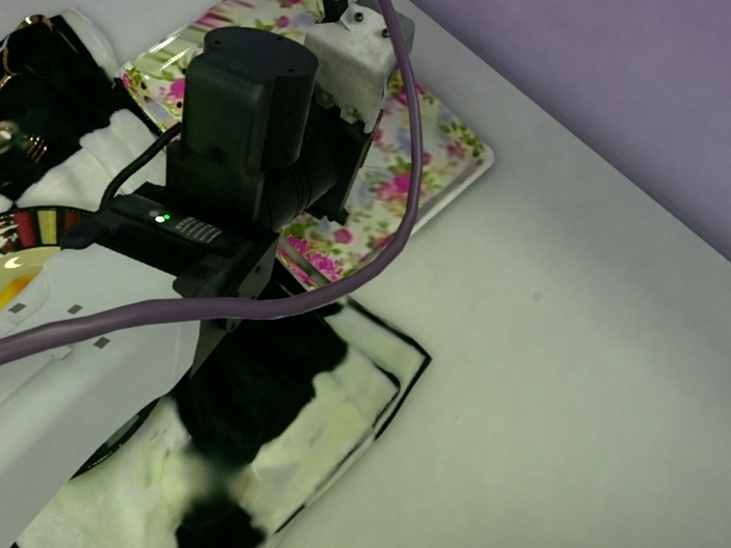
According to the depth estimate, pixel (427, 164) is 52.4cm from the camera.
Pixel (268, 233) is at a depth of 29.8cm.
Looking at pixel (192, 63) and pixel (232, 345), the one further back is pixel (232, 345).
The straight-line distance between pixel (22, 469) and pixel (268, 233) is 16.0cm.
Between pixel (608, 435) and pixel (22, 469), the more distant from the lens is pixel (608, 435).
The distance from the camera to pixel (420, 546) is 43.2cm.
